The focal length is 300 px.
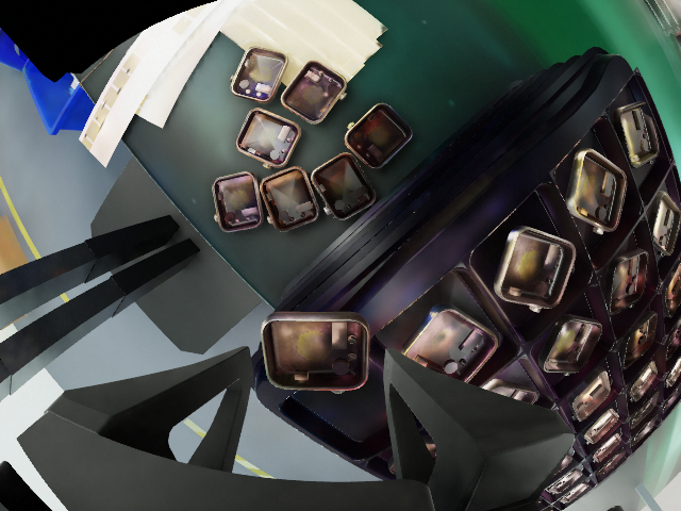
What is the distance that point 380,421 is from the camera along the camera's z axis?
0.158 m

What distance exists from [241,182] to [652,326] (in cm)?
36.1

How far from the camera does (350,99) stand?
0.688ft

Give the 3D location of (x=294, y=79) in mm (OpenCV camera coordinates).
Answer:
(-35, -132, 195)

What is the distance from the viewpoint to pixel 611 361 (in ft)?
0.488

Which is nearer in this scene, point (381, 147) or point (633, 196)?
point (633, 196)

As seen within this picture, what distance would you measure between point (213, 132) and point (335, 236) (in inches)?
5.27

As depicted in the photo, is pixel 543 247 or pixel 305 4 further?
pixel 305 4

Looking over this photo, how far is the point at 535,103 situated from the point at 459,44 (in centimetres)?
13.0

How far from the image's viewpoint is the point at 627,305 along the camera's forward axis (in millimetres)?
132

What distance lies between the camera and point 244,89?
20.4 centimetres

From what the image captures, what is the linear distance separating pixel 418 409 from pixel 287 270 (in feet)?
0.635

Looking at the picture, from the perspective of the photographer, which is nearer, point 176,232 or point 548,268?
point 548,268

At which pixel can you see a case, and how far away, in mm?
[342,346], 123 mm

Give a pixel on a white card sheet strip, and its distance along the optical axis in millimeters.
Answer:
[118,101], 196 millimeters

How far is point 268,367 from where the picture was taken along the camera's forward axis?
0.399 feet

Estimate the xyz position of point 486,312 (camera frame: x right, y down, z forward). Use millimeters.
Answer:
(75, 29, 139)

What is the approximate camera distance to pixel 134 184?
74.1cm

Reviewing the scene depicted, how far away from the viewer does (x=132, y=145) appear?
0.214 m
